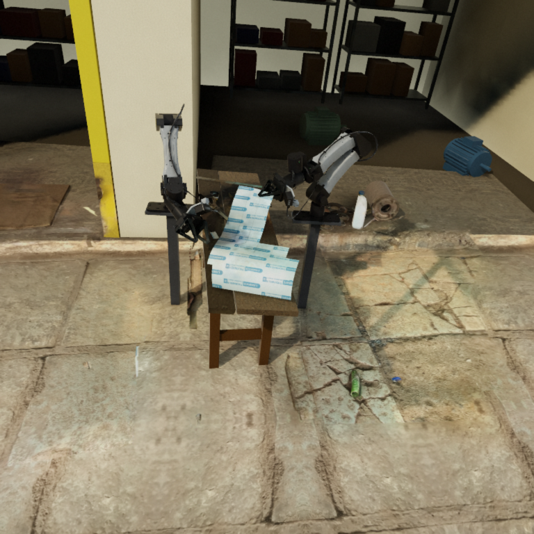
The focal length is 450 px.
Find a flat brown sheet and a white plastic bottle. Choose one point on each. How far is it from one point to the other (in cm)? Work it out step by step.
Flat brown sheet: pixel (23, 213), depth ≈ 259.4 cm
White plastic bottle: pixel (359, 220), depth ≈ 260.2 cm
Offset across the image ≈ 195.4 cm
Depth offset = 260.2 - 259.4 = 0.8 cm
Total distance = √(offset across the image² + depth offset²) = √(195.4² + 0.8²) = 195.4 cm
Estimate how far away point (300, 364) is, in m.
1.921
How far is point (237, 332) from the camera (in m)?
1.784
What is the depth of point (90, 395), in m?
1.719
